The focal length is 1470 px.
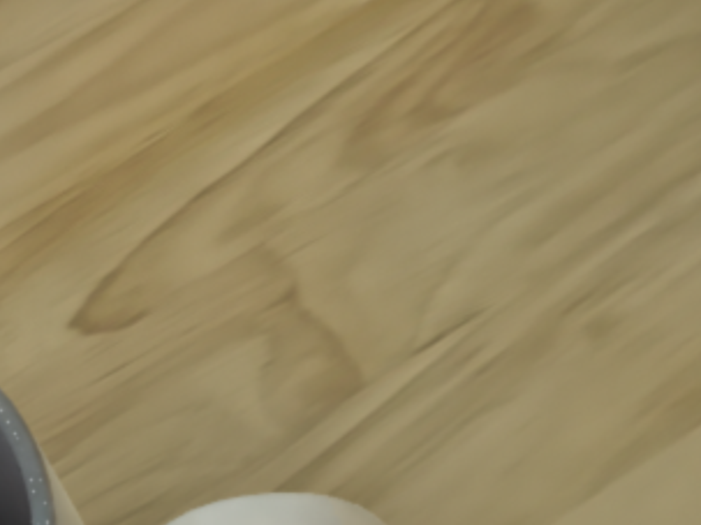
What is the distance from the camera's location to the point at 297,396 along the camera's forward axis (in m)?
0.327

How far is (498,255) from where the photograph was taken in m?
0.341

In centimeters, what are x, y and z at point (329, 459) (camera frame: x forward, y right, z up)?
(31.6, -0.4, -4.2)

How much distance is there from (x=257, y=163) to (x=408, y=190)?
1.60 inches

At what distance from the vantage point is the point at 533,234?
343mm

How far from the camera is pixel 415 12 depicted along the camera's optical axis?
0.395 metres

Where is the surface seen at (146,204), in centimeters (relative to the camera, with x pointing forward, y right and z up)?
(37.1, -5.1, 1.5)

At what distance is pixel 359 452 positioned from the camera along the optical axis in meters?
0.315

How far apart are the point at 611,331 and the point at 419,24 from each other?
0.110 meters

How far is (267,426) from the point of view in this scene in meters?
0.324

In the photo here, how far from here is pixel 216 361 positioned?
33.7 centimetres

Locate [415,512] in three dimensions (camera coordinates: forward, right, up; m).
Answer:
(0.304, 0.013, -0.051)

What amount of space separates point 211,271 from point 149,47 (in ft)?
0.277

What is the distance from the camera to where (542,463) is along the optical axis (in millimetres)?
306

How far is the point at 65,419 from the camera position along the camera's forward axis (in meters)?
0.335

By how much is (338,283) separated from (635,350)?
0.225 feet
